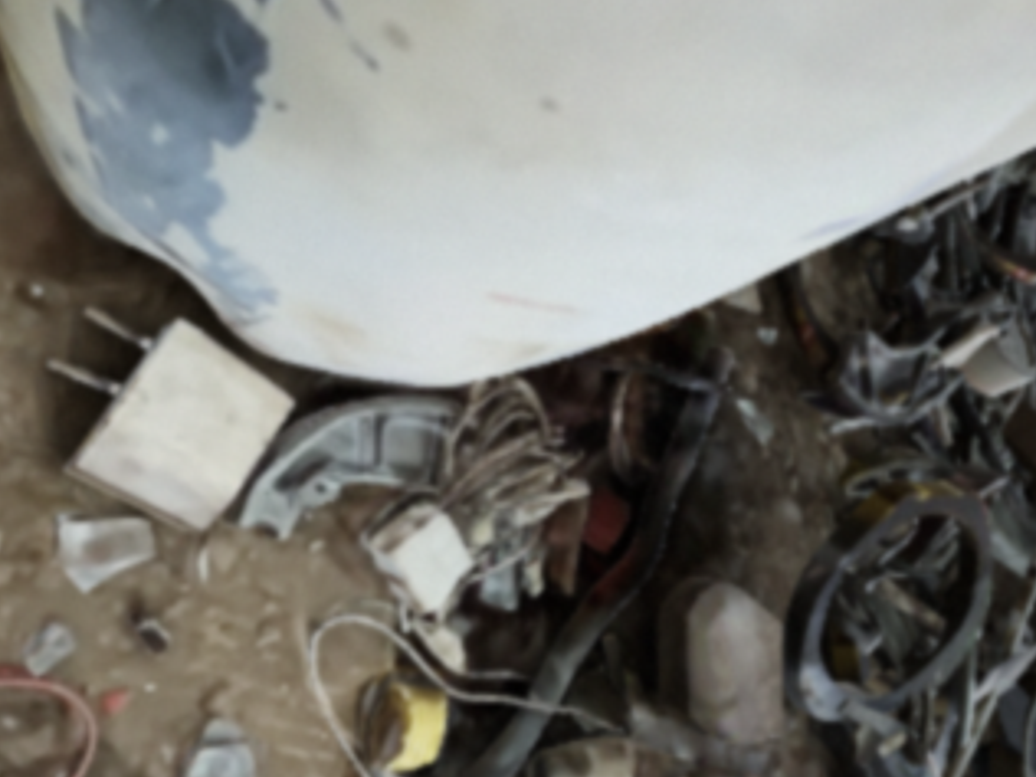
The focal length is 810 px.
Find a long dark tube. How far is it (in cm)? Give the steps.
Location: (660, 499)
Endpoints: (551, 704), (718, 394)
Span in the image = √((718 − 551)² + (704 − 394)²) = 352 px
True span ≈ 17.5 cm
Distance = focal length × true span ÷ span in the image = 810 × 17.5 ÷ 352 = 40.3 cm
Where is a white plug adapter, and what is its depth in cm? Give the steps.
Location: (195, 437)
Endpoints: (80, 367), (248, 475)
Span in the image = √((248 − 80)² + (475 − 367)²) = 200 px
True span ≈ 6.6 cm
Distance = focal length × true span ÷ span in the image = 810 × 6.6 ÷ 200 = 26.7 cm
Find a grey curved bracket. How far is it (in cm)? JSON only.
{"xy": [391, 447], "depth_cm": 32.0}
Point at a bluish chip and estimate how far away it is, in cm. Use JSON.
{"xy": [231, 758], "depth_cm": 31.4}
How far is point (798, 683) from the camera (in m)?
0.429
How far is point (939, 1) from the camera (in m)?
0.098
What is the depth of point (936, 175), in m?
0.153
